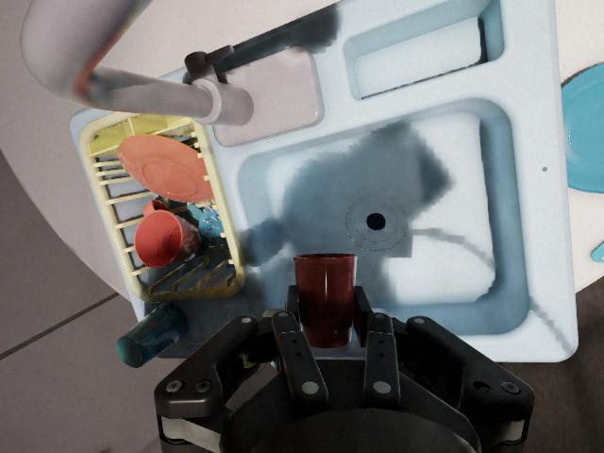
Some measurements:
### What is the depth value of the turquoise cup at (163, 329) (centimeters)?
29 cm.

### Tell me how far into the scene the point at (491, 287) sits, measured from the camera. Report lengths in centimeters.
27 cm.

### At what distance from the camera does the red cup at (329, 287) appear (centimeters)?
18 cm.

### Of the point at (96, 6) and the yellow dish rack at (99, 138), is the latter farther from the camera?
Yes.

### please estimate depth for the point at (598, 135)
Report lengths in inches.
10 in.

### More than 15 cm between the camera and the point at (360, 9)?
Yes.

